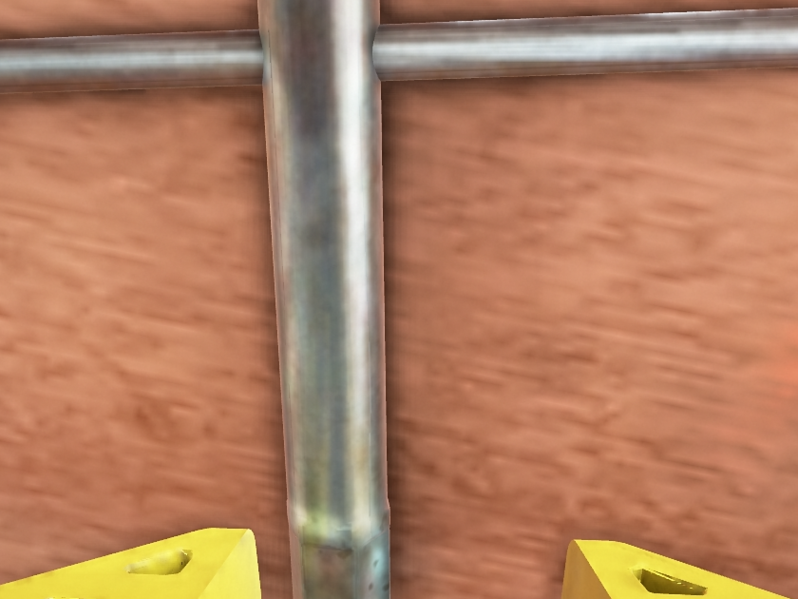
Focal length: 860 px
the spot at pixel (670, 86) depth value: 9.0 cm
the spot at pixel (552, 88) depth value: 9.0 cm
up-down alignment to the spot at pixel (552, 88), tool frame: 4.8 cm up
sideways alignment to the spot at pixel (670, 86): 2.5 cm to the right
